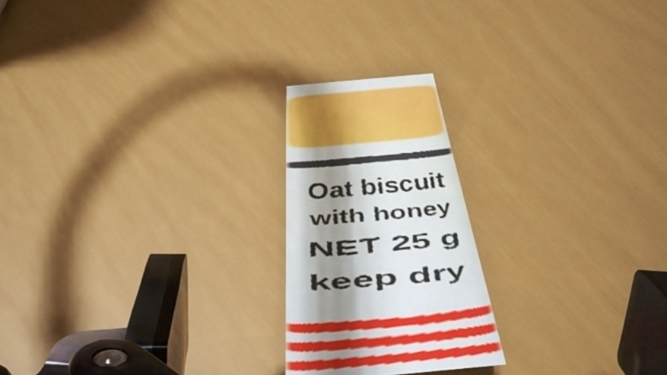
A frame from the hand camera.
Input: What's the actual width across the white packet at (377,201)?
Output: 4.9 centimetres
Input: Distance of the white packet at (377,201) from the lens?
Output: 21.7 centimetres
